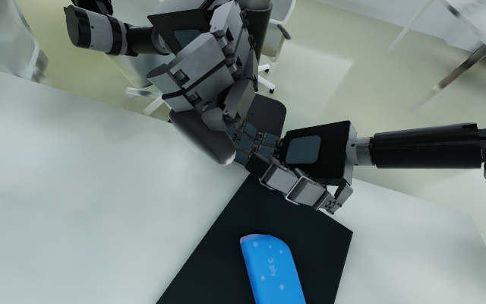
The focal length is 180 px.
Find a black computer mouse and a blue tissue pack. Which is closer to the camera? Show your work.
Black computer mouse: pixel (216, 150), depth ≈ 26.3 cm
Blue tissue pack: pixel (266, 265), depth ≈ 29.3 cm
Compare the depths: 26.3 < 29.3
Answer: black computer mouse
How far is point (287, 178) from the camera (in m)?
0.240
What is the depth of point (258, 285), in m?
0.280
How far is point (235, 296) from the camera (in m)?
0.294
